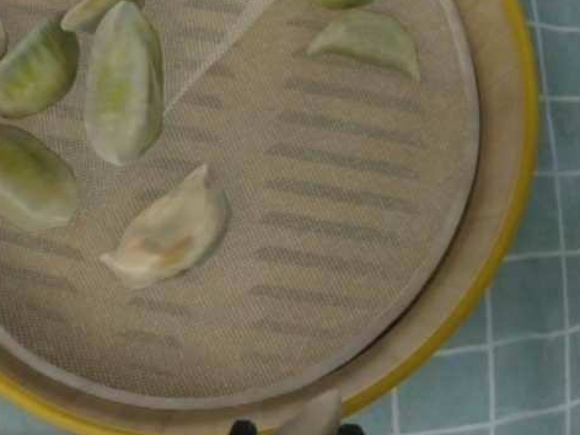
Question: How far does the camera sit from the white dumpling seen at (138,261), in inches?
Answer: about 7.8 inches

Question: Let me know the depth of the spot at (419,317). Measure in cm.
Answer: about 21.0 centimetres

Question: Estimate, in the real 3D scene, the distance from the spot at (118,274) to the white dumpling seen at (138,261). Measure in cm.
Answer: about 2.1 centimetres

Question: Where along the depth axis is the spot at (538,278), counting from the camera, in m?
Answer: about 0.257 metres

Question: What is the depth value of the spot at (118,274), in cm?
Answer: about 21.3 centimetres

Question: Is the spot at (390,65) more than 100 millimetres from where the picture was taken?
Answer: yep

